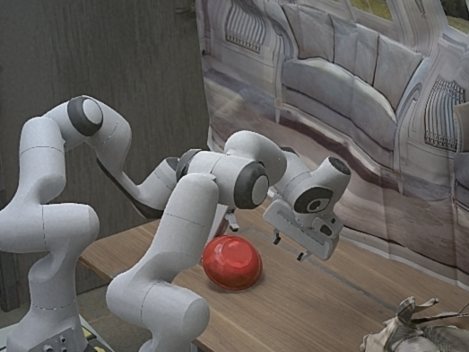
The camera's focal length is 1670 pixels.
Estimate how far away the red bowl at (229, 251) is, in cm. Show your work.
True size ≈ 16.0 cm
Opposite edges: (201, 263), (261, 263)
Apparent size = 261 - 201 = 60 px
Distance from the camera = focal length × true size / apparent size = 1670 × 16.0 / 60 = 445.3 cm
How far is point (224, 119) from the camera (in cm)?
502.4
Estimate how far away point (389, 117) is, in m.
4.340
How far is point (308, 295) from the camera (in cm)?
437.9
